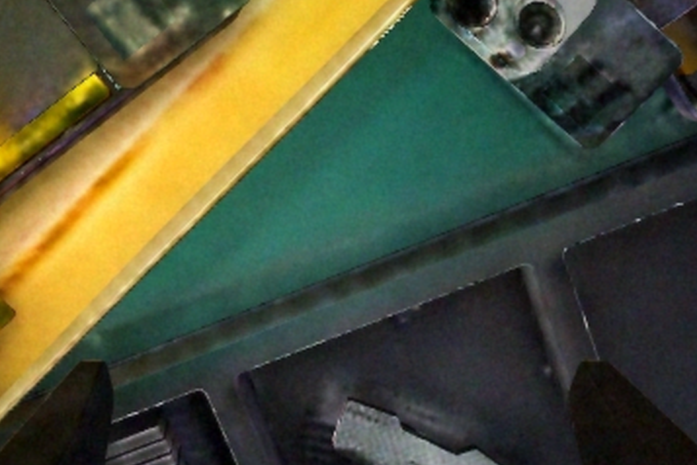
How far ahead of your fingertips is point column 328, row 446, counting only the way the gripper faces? 6.4 cm
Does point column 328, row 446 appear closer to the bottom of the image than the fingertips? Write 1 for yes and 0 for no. 1
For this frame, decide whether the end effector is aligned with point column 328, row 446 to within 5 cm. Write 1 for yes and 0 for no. 0
